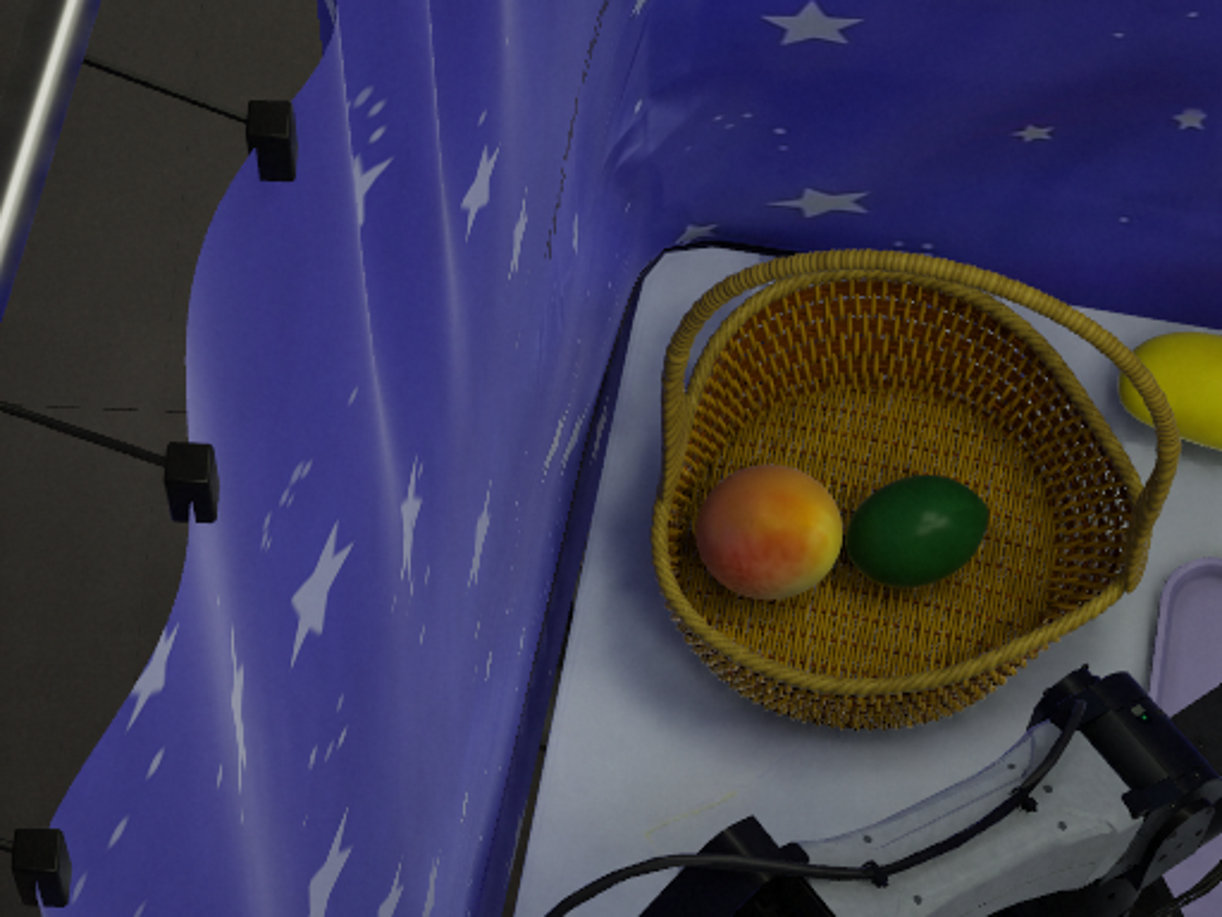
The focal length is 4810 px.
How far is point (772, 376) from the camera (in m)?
2.597
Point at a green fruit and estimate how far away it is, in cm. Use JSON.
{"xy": [934, 519], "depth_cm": 247.8}
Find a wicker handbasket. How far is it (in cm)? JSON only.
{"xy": [860, 698], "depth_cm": 243.6}
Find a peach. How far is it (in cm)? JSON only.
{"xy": [788, 528], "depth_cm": 246.5}
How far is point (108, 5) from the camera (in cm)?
357.1
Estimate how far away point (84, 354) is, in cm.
344.0
